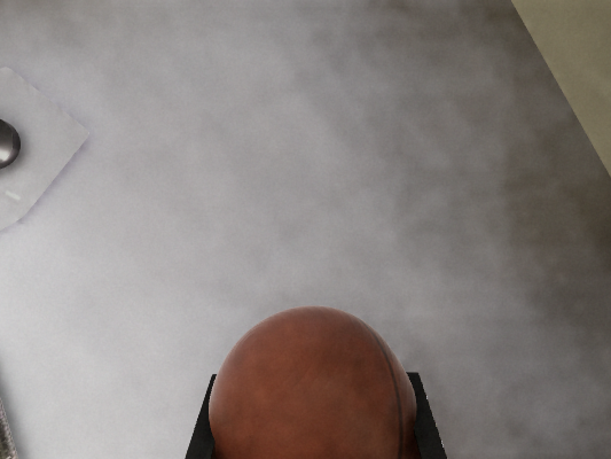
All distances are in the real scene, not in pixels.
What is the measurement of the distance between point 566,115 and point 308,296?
16.9 cm

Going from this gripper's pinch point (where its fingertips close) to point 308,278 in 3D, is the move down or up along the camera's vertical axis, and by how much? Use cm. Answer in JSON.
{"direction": "up", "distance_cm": 3.1}

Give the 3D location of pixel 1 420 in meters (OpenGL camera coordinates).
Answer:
(-0.127, -0.080, -0.164)

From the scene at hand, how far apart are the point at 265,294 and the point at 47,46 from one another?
0.150 meters

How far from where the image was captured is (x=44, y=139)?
6.86 inches

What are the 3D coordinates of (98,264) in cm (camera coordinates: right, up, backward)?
(-9.4, -1.6, -17.7)

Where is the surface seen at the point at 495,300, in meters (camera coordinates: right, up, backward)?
(0.098, -0.036, -0.200)

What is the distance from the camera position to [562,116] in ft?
0.681

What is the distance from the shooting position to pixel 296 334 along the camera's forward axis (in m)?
0.105

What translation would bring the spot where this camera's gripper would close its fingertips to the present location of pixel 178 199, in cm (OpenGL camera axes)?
(-6.3, 6.9, -5.0)

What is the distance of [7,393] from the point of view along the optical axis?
0.171m

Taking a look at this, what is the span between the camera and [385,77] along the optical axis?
0.644 ft

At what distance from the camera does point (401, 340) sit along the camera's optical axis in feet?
0.634

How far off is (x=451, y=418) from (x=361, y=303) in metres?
0.074

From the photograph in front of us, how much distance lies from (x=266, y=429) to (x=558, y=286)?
183mm

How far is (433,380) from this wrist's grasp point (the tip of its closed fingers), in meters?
0.090

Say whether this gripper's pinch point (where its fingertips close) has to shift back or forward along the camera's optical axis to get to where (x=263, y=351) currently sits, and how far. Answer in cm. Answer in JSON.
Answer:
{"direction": "back", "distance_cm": 2.9}

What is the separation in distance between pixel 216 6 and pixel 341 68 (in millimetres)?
66

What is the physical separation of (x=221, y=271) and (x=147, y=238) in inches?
1.46

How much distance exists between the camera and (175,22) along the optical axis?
0.185 m

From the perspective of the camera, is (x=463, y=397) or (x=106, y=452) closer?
(x=106, y=452)

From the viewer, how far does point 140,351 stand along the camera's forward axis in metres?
0.178

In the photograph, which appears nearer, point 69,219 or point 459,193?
point 69,219

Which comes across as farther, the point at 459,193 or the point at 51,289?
the point at 459,193

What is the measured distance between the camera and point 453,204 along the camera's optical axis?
199 mm
